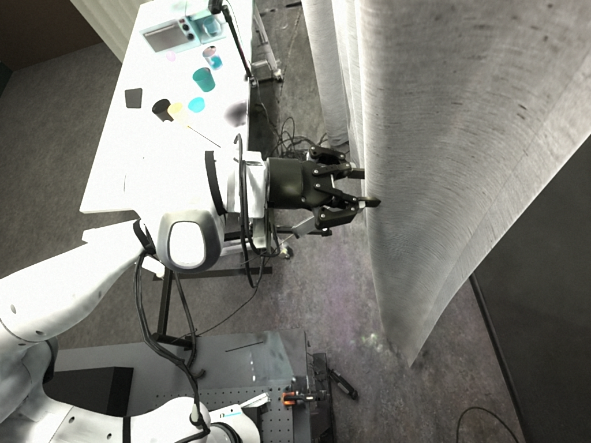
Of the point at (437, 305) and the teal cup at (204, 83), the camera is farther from the teal cup at (204, 83).
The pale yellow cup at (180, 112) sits 1.72 meters from the camera.
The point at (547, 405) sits 1.49 meters from the camera.
